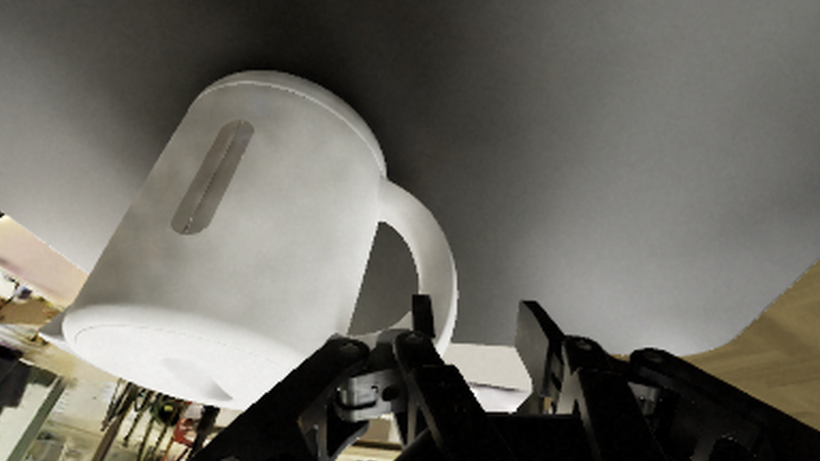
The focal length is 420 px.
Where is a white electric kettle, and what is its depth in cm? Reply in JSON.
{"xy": [306, 169], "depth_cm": 20.5}
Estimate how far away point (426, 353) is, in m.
0.116
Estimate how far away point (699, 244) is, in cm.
30.2
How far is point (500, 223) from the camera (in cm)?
31.4
